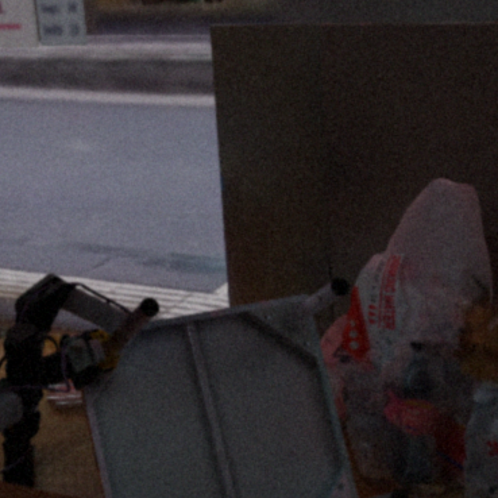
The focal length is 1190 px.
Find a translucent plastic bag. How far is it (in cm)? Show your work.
Pixel: (362, 382)
Edges: (368, 476), (383, 253)
Apparent size = sqrt((383 - 368)**2 + (476 - 253)**2) = 224 px
True size ~ 48.8 cm
Distance = focal length * true size / apparent size = 1190 * 48.8 / 224 = 259.2 cm
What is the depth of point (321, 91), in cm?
295.7
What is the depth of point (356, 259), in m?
3.051
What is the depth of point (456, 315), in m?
2.527
